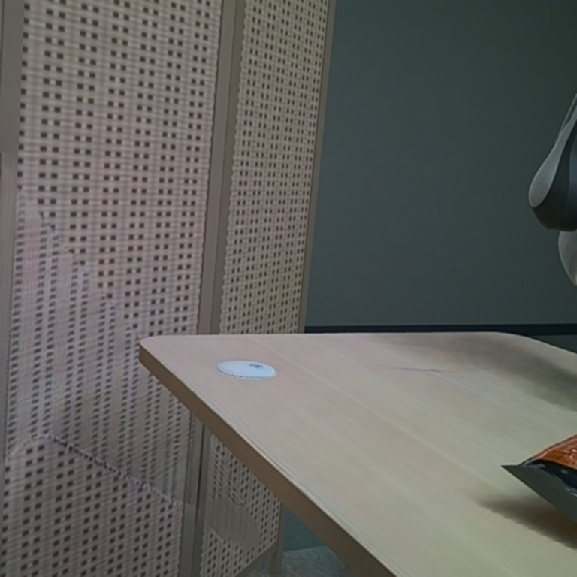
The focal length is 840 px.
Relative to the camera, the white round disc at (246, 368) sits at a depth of 1.06 metres.
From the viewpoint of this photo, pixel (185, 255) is 1.50 metres away.
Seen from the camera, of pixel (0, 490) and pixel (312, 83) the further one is pixel (312, 83).
